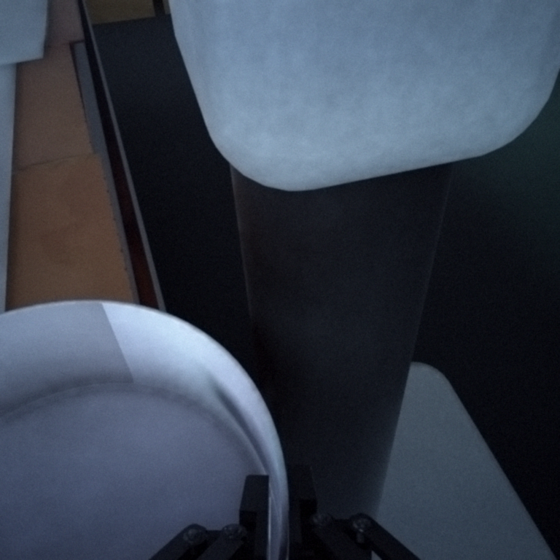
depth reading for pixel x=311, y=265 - 28 centimeters
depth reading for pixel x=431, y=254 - 31 centimeters
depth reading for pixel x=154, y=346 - 20 centimeters
